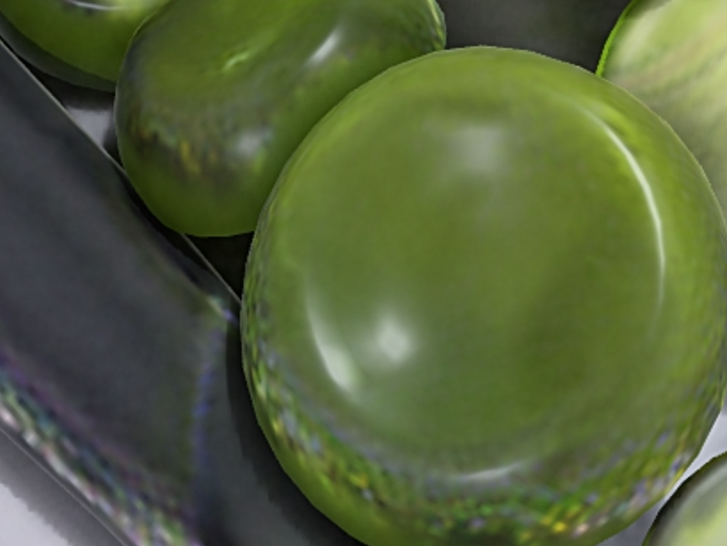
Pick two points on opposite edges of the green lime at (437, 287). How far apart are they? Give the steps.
True size ≈ 5.2 cm
Edges: (266, 202), (712, 425)
Size in the image = √((712 − 266)² + (425 − 202)²) = 499 px
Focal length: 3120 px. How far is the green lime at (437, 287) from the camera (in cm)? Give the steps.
Distance = focal length × true size / size in the image = 3120 × 5.2 / 499 = 32.5 cm
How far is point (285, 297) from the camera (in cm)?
32.2
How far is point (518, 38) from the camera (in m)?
0.365
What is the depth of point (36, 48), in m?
0.359
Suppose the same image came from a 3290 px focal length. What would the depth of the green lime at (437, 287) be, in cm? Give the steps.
Distance = focal length × true size / size in the image = 3290 × 5.2 / 499 = 34.3 cm
